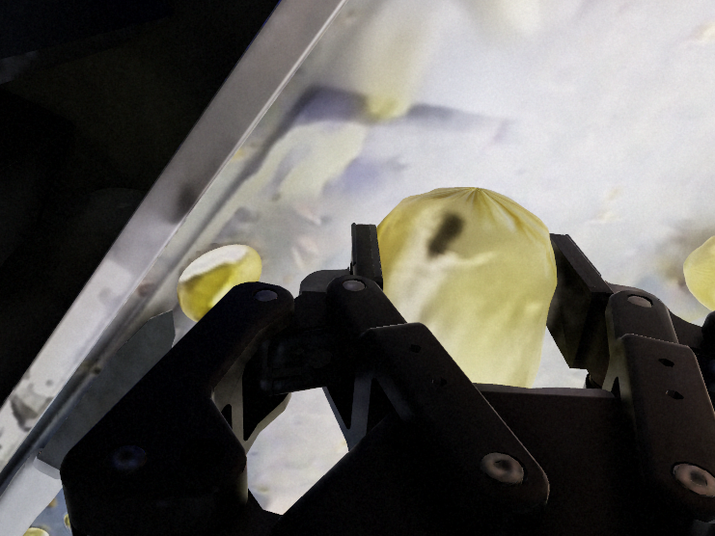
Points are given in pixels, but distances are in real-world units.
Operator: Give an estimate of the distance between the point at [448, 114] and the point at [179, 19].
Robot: about 88.1 centimeters
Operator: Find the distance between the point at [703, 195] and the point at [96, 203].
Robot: about 92.0 centimeters
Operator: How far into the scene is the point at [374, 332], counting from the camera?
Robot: about 10.2 centimeters
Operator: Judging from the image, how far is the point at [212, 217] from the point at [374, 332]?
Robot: about 19.1 centimeters
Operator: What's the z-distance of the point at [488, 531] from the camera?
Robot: about 7.3 centimeters
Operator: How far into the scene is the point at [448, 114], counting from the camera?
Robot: about 25.3 centimeters
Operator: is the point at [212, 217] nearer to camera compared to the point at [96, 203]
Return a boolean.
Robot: true
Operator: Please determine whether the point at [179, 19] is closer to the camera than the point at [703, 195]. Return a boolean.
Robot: false
